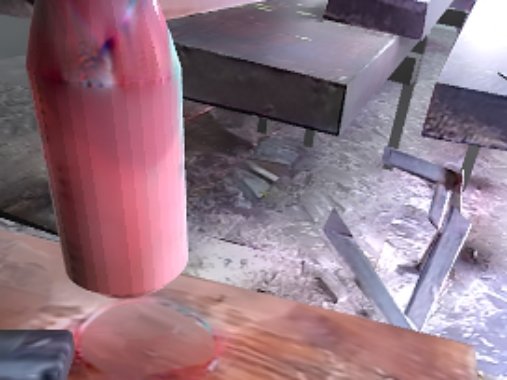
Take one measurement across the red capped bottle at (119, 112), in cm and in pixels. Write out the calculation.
Actual size ≈ 5.4 cm
Endpoints: (35, 115), (182, 110)
Size in the image = √((182 - 35)² + (115 - 110)²) = 147 px
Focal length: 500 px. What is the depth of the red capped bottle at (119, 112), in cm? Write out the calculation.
Depth = focal length · actual size / size in the image = 500 · 5.4 / 147 = 18.4 cm
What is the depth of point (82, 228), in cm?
20.8
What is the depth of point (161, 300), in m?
0.290
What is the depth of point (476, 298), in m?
1.643
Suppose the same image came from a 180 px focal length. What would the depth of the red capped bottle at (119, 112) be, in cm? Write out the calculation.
Depth = focal length · actual size / size in the image = 180 · 5.4 / 147 = 6.6 cm
